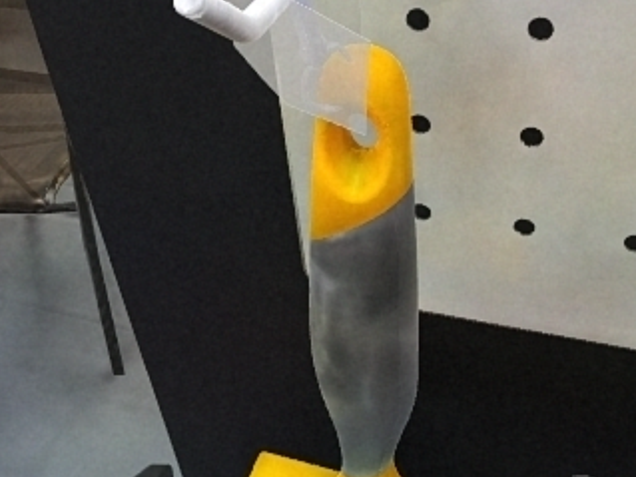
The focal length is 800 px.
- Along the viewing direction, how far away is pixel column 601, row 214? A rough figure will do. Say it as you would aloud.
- eight inches
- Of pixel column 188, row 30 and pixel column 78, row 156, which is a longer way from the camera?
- pixel column 78, row 156
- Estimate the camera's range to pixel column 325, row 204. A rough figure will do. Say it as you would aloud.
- six inches
